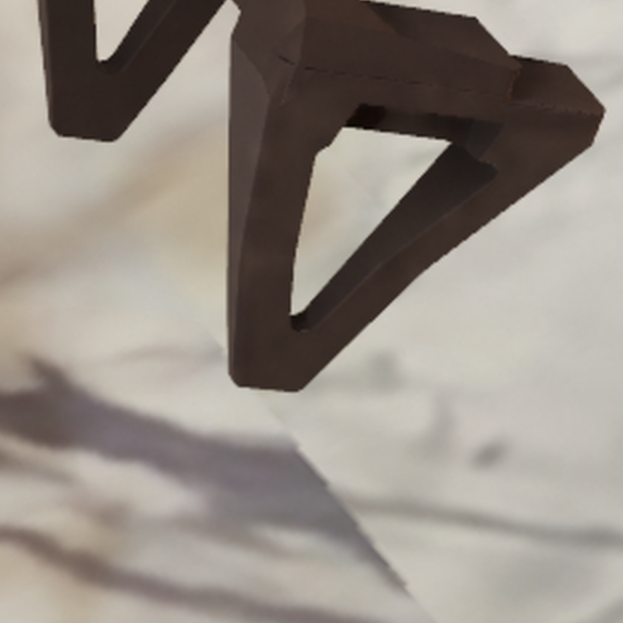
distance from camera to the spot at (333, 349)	34.8 in
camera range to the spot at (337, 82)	32.6 in
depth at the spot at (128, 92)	37.5 in
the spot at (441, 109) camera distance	33.1 in
